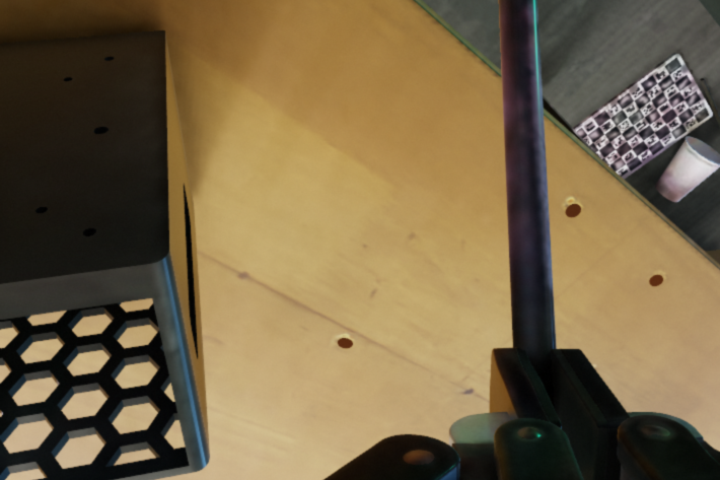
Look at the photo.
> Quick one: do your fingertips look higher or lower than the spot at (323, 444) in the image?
higher
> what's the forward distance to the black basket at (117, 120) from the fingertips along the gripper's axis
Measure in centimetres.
about 7.6 cm
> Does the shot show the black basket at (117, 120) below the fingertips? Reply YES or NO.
NO
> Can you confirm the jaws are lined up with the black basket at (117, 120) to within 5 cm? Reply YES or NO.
NO
